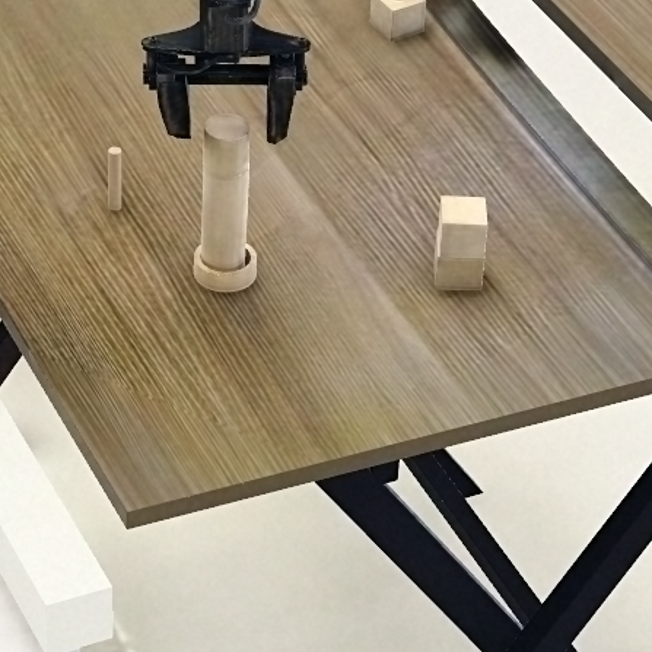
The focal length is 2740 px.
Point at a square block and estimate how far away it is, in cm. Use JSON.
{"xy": [398, 6], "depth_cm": 201.4}
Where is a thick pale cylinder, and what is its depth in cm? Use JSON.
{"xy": [231, 215], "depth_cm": 174.0}
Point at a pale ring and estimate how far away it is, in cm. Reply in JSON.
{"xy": [250, 274], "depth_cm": 177.4}
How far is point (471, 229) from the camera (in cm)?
176.3
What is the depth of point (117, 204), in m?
1.827
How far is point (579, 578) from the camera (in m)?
1.818
